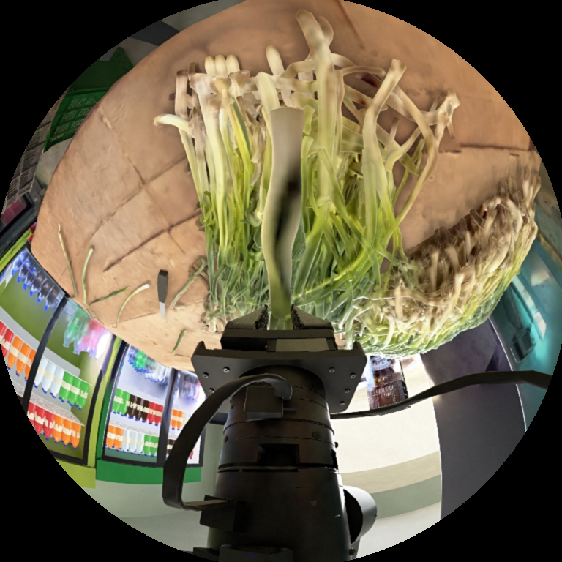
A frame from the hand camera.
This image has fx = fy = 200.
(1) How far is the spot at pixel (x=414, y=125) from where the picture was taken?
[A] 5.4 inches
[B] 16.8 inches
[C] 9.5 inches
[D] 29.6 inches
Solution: A
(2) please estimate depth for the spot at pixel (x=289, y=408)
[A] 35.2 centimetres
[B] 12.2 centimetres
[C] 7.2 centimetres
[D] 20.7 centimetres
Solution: C
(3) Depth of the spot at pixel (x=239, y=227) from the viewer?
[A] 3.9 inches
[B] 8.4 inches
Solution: B
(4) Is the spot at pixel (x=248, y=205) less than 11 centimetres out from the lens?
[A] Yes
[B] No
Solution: B
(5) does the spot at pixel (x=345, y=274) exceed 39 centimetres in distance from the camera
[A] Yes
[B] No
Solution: B
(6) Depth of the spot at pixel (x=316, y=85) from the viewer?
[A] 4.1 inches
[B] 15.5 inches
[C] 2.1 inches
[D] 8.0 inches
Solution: A
